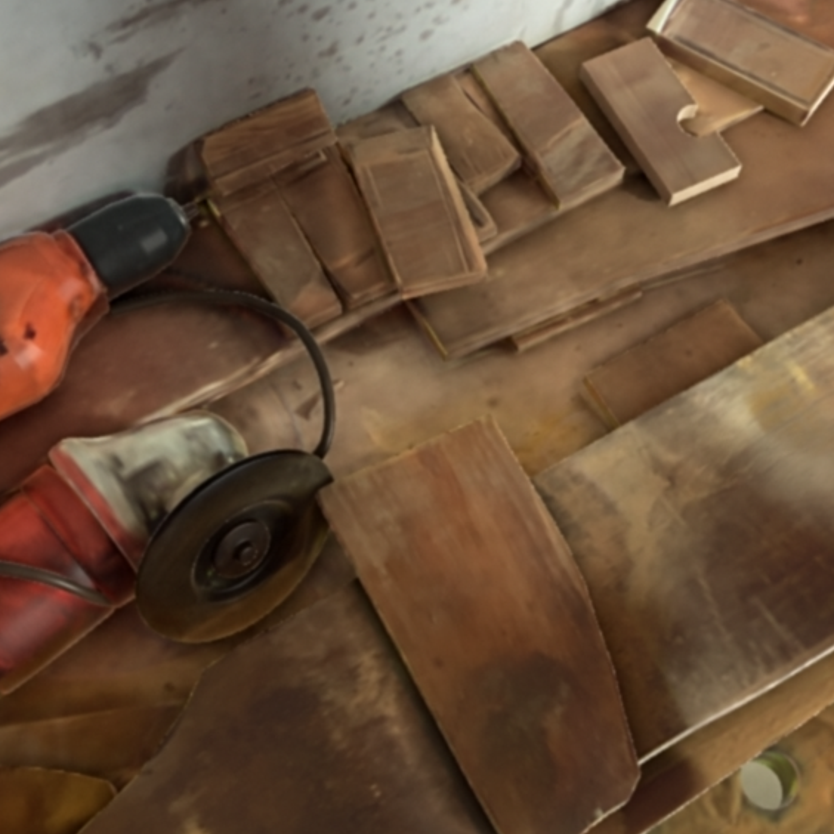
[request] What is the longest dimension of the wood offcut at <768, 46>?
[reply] Roughly 0.105 m
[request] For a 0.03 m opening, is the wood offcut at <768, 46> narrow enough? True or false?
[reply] False
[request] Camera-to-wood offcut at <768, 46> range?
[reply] Roughly 0.795 m
